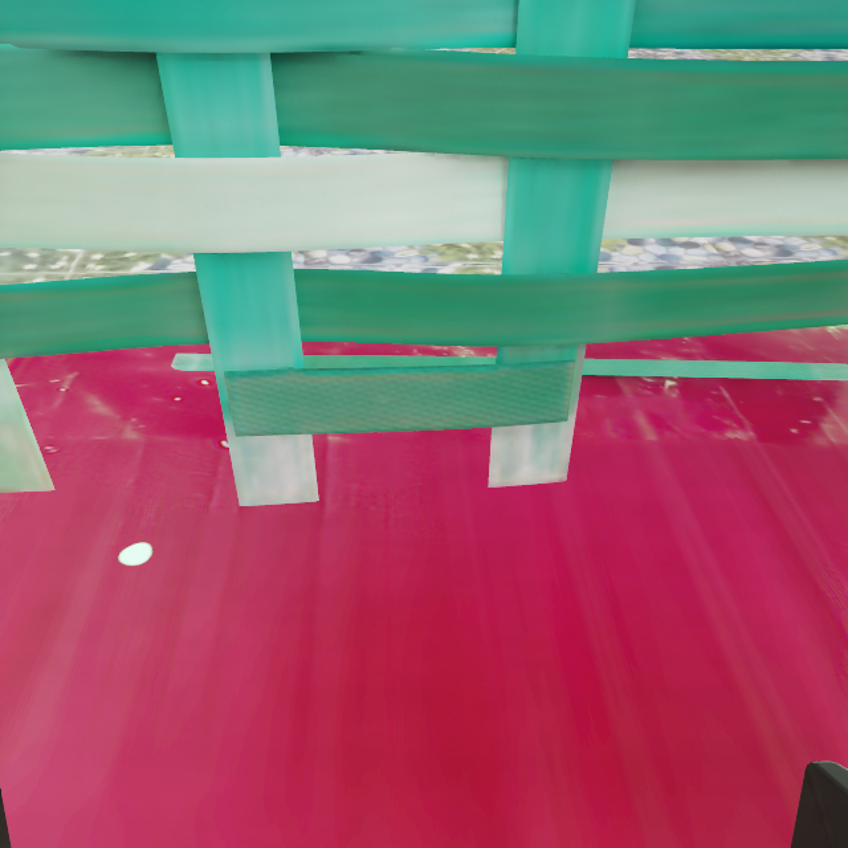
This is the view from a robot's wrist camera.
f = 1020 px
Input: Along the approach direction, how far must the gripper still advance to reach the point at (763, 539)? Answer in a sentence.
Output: Along where the gripper points, the separation between its tips and the point at (763, 539) is 0.215 metres.
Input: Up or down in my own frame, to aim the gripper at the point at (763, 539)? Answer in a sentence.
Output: For pointing at the point at (763, 539), the required vertical shift in the gripper frame is down.
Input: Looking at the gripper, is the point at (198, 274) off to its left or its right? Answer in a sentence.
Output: Horizontally, the point at (198, 274) is offset from the gripper to the left.
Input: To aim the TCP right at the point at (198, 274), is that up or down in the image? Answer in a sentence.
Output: In this camera frame, the fingers aim at the point at (198, 274) once they move up.
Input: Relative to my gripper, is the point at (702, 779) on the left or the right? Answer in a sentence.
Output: The point at (702, 779) is positioned to the gripper's right.
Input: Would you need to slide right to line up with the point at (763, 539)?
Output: yes
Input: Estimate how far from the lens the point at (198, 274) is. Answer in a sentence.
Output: The point at (198, 274) appears at a camera distance of 0.167 metres.
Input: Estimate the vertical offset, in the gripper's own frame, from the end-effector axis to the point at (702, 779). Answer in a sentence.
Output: In the end effector's frame, the vertical correction needed to align with the point at (702, 779) is 0.099 metres down.
